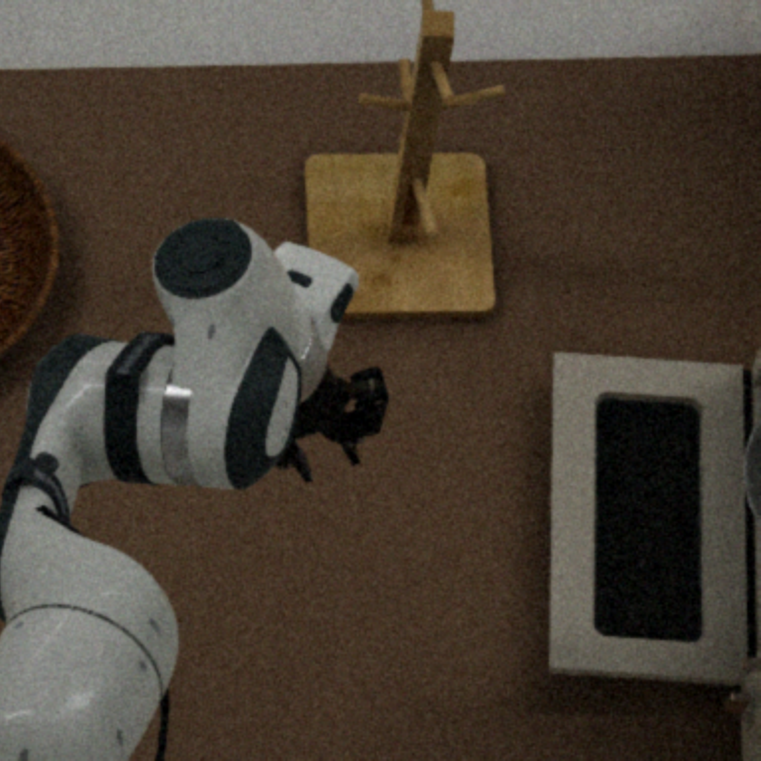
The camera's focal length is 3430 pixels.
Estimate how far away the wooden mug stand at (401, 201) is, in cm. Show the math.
True span ≈ 22.7 cm
Edges: (396, 318), (408, 59)
Apparent span = √((408 − 396)² + (318 − 59)²) = 259 px
Depth = focal length × true span ÷ apparent span = 3430 × 22.7 ÷ 259 = 300.6 cm
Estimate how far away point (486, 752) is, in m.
2.81
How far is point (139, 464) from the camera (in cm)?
235.2
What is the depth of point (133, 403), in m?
2.34
